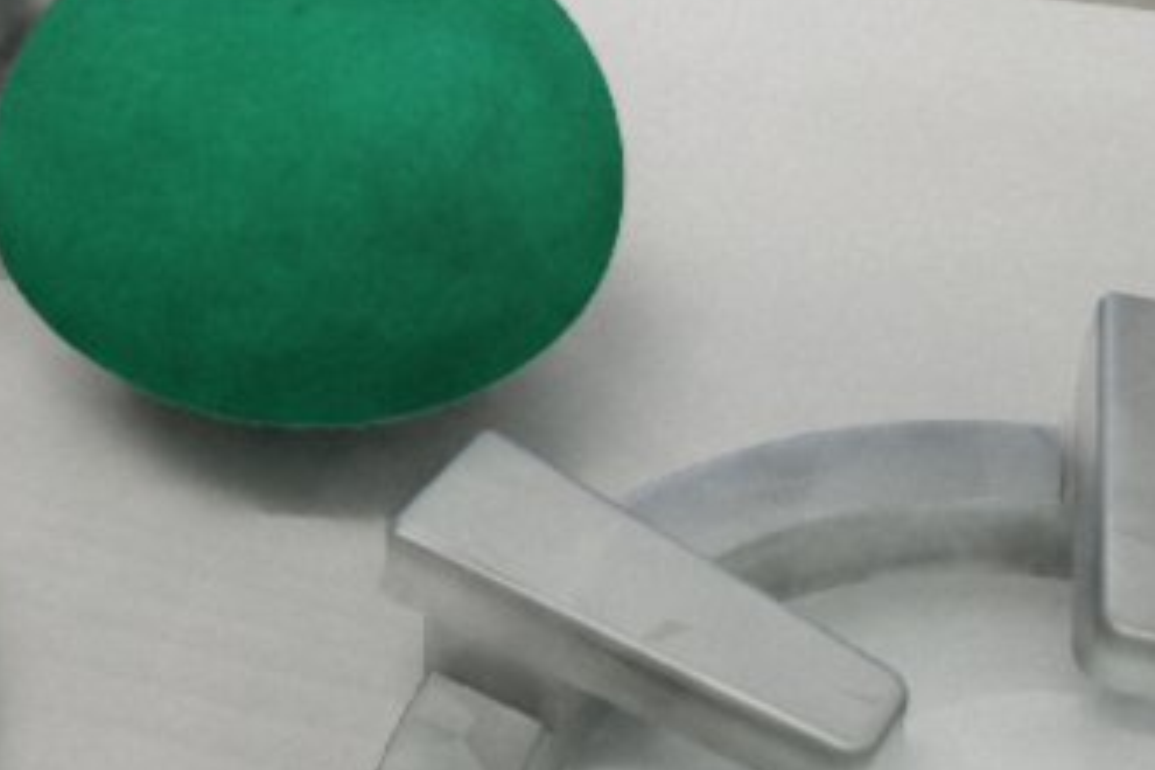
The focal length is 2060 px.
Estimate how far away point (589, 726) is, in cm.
19.8
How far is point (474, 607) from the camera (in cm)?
18.2
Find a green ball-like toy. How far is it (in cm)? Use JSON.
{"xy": [386, 113], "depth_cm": 18.8}
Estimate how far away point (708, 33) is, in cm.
29.9
